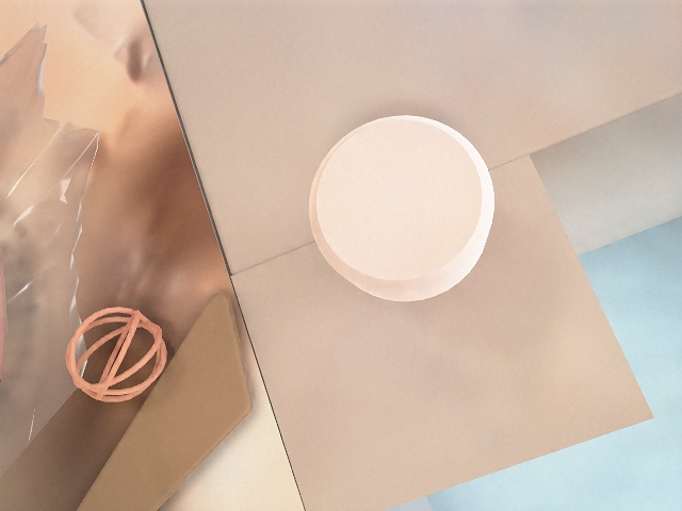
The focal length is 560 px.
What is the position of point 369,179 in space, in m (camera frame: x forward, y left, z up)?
(0.226, -0.011, 0.031)

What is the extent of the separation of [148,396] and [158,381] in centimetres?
1.0

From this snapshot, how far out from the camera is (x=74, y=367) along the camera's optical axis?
295 mm

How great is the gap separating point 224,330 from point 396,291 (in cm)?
13.6

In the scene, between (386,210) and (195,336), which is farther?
(195,336)

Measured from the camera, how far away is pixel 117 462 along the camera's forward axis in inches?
12.53

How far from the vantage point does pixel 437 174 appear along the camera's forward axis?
22.1 cm

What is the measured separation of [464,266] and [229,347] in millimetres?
156

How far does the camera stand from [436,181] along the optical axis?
22.0cm

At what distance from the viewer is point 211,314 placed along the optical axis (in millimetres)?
322

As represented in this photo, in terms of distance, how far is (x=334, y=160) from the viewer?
0.230 m

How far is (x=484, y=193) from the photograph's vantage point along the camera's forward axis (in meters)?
0.217

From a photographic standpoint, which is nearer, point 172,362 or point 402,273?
point 402,273

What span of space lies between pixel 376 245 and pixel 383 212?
0.53 inches

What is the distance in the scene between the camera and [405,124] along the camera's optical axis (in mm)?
227

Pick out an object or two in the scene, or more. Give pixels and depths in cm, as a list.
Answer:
- brown slab (158,467): 31.3 cm
- pale pink knob (375,205): 22.3 cm
- pink wireframe ball (93,389): 29.3 cm

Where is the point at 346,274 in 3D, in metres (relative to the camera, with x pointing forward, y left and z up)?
(0.226, -0.002, -0.008)

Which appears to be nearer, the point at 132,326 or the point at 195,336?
the point at 132,326
